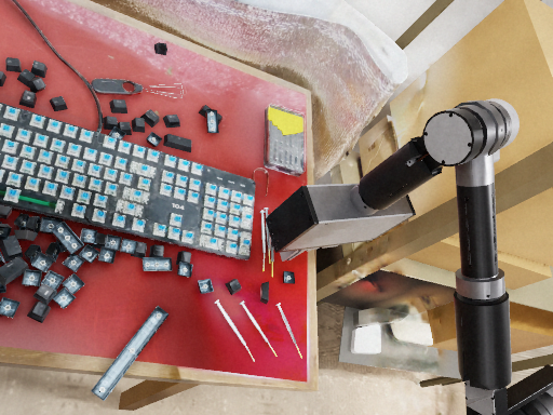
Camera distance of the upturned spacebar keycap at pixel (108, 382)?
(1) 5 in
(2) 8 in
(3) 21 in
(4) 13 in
3

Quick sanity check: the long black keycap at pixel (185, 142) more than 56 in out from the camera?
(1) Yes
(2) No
2

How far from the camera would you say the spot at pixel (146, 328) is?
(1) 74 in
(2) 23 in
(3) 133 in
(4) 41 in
2

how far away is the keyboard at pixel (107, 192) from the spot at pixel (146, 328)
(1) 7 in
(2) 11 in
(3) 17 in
1

